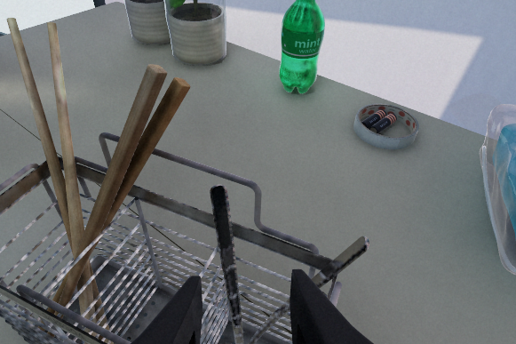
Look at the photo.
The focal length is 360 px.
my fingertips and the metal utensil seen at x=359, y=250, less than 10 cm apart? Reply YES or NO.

YES

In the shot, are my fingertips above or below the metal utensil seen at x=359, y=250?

below

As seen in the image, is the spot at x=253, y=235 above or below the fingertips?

above

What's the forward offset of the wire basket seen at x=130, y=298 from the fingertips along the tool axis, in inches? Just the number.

5.7

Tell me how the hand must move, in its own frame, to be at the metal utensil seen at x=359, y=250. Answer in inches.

2.1 to the right, 1.1 down, 2.1 forward

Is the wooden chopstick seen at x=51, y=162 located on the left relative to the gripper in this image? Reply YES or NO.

YES

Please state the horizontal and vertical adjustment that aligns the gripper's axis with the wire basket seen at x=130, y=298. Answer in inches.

3.9 to the left, 5.9 down

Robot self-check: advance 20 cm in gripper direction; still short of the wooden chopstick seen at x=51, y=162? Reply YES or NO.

NO

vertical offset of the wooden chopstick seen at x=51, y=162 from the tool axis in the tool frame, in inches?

0.8 down

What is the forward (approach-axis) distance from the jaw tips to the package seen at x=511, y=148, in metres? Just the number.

0.233

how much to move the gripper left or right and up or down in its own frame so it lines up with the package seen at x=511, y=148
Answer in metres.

0.252 to the right, 0.054 down

